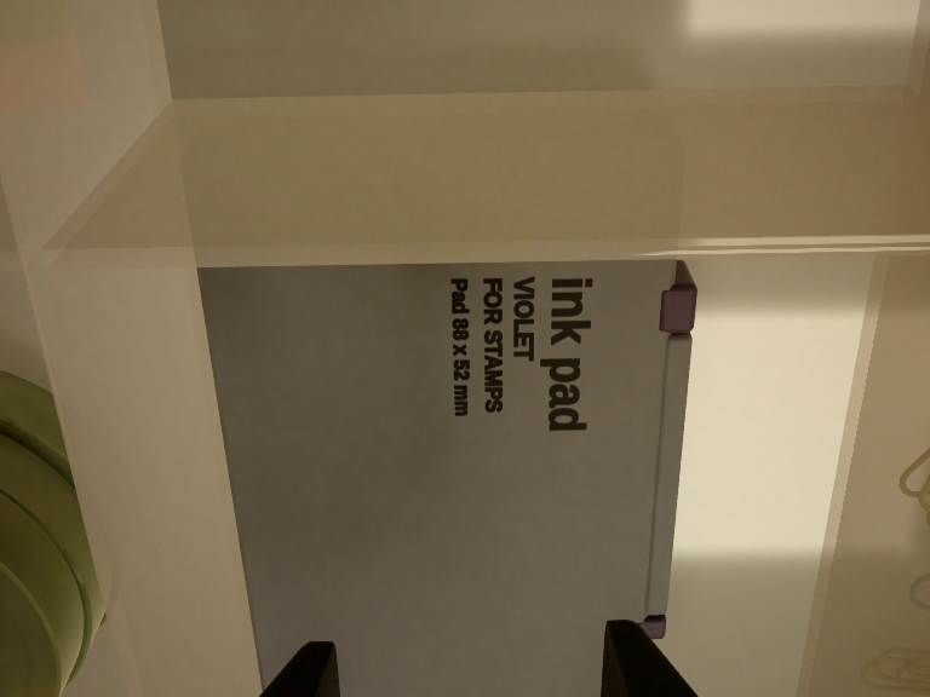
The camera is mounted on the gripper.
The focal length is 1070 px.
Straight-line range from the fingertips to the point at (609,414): 4.6 cm.
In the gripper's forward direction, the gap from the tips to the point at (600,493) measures 4.1 cm.
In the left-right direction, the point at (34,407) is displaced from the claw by 6.2 cm to the left.
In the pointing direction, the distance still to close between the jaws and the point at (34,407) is 4.5 cm.
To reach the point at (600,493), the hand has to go right.
